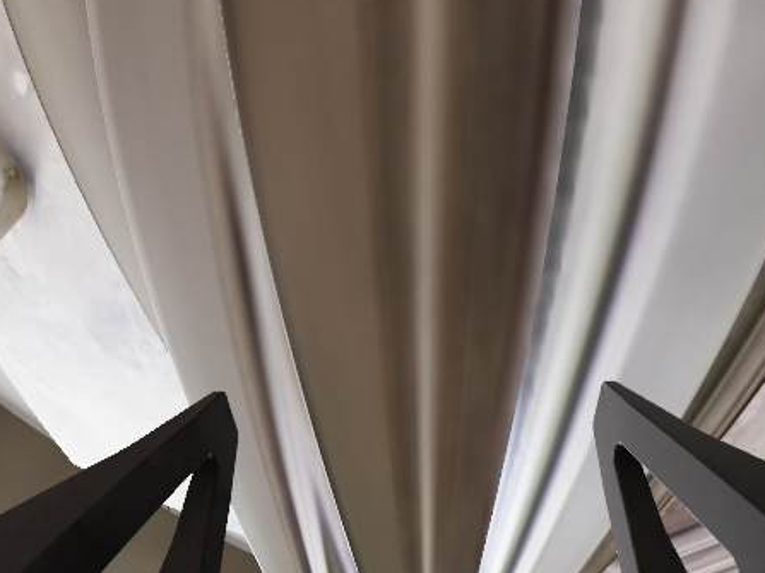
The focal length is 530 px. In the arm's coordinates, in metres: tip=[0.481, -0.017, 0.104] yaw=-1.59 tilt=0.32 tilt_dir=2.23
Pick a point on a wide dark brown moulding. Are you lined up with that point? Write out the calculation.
Wide dark brown moulding: pixel (367, 166)
Spot straight below the gripper: (446, 298)
Error right in the image: about -0.018 m
Error up in the image: about 0.041 m
Image right, in the arm's axes = (cos(yaw), sin(yaw)) = (cos(-1.59), sin(-1.59)) = (-0.019, -1.000)
Image up, in the arm's axes = (-sin(yaw), cos(yaw)) = (1.000, -0.019)
Move = error right * image right + error up * image up = -0.018 * (-0.019, -1.000) + 0.041 * (1.000, -0.019) = (0.041, 0.017) m
Goal = tip + move = (0.481, -0.017) + (0.041, 0.017) = (0.522, 0.000) m
Distance to move = sqrt(0.041^2 + 0.017^2) = 0.044 m
Lined up (within 0.02 m)? 0.044 >= 0.02, so no
